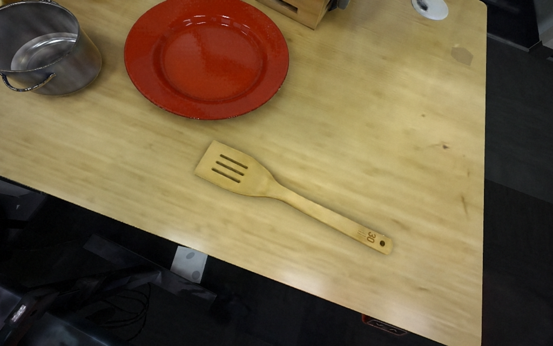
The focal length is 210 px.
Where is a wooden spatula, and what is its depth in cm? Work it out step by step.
Position in the image: (250, 184)
Endpoints: (202, 156), (392, 241)
Apparent size = √((392 - 202)² + (241 - 156)²) = 208 px
Physical size ≈ 29.6 cm
Depth = focal length · physical size / apparent size = 210 · 29.6 / 208 = 29.9 cm
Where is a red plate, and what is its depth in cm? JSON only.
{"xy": [211, 46], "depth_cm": 36.6}
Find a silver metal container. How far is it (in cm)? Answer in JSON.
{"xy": [61, 47], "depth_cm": 32.9}
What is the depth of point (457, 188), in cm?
34.4
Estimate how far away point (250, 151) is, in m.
0.318
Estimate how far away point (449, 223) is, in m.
0.324
